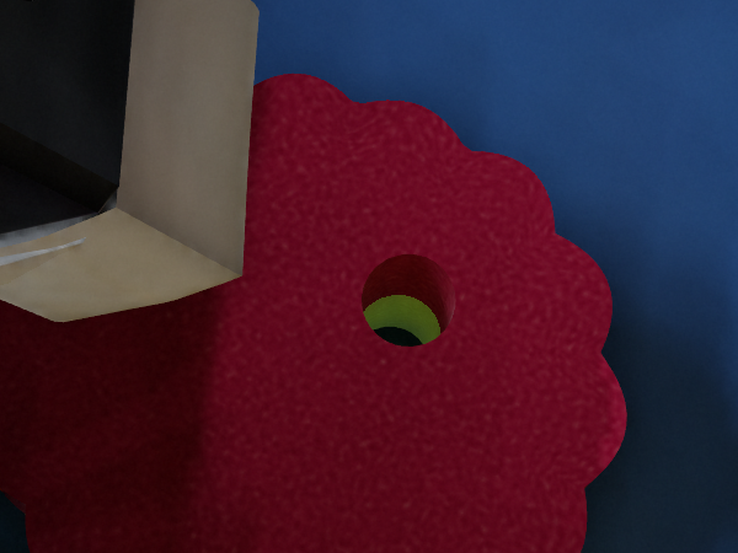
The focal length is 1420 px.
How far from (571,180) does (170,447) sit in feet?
0.34

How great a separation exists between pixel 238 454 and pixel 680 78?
5.10 inches

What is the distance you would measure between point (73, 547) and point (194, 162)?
0.327 ft

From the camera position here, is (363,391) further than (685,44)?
No

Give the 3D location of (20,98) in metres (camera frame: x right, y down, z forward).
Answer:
(-0.028, -0.014, 0.114)

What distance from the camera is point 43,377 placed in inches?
8.81

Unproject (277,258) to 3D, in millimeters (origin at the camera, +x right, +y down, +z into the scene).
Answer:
(-15, -3, 233)

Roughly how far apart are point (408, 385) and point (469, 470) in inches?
0.65

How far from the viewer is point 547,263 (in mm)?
236

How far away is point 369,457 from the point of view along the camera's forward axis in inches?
8.76

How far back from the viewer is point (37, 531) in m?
0.22

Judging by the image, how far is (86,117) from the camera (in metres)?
0.12

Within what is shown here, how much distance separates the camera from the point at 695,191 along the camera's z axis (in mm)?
284

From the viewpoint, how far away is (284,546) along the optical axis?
0.22 meters

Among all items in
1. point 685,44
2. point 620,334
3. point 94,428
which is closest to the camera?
point 94,428

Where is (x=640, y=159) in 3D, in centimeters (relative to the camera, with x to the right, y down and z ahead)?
(5.4, -2.3, 28.6)

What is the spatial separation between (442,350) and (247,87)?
93mm

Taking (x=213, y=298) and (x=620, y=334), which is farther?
(x=620, y=334)

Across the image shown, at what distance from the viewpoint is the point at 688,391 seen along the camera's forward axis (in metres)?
0.27

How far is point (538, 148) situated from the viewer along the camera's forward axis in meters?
0.28

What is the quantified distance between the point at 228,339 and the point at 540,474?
5.4 centimetres

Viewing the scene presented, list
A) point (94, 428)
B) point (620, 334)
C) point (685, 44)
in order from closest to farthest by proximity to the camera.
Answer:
point (94, 428), point (620, 334), point (685, 44)
